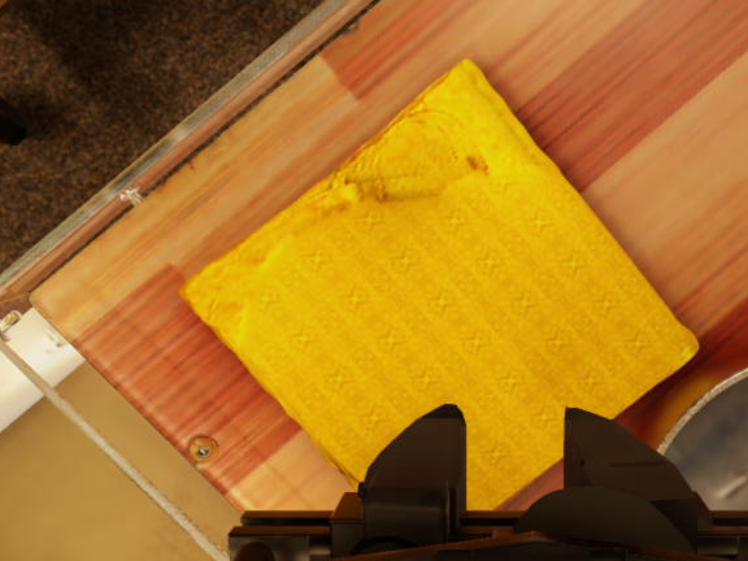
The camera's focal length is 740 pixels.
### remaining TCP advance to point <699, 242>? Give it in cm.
5.6 cm

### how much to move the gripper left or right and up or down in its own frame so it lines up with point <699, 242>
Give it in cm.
right: 5.8 cm; up: 4.7 cm

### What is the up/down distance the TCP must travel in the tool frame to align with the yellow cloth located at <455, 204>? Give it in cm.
up: 5.8 cm

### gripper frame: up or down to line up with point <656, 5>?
up

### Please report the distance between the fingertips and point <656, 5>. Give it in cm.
13.3 cm

